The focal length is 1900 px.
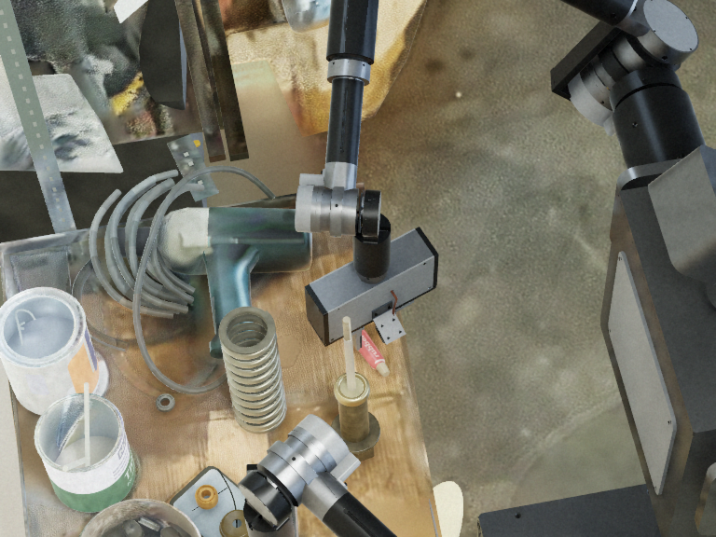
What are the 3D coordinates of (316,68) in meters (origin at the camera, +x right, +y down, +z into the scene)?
(-0.082, -0.395, 3.741)

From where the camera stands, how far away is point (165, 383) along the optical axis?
2.273m

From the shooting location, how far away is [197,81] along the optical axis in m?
2.992

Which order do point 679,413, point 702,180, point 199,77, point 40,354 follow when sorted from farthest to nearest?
point 199,77
point 40,354
point 679,413
point 702,180

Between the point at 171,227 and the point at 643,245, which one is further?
the point at 171,227

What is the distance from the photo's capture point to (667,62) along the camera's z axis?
220.7cm

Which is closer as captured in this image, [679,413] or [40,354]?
[679,413]

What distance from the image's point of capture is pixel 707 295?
1955mm

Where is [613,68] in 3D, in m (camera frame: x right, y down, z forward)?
(0.299, -0.234, 2.213)

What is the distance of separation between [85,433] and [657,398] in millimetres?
680

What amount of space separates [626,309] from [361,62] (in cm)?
39.6

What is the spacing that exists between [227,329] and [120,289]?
0.900ft

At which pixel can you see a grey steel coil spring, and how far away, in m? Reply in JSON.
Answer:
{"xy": [255, 371], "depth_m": 2.175}

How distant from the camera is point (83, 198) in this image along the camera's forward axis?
3524 millimetres

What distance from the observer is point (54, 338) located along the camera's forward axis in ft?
7.584

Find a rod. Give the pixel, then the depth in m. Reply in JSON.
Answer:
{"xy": [85, 392], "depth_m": 2.203}

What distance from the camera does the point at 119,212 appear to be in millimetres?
2402

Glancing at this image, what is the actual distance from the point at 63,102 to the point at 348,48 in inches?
40.82

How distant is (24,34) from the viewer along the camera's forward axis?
10.420 feet

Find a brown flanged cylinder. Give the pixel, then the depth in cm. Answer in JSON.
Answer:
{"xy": [354, 408], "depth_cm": 216.3}
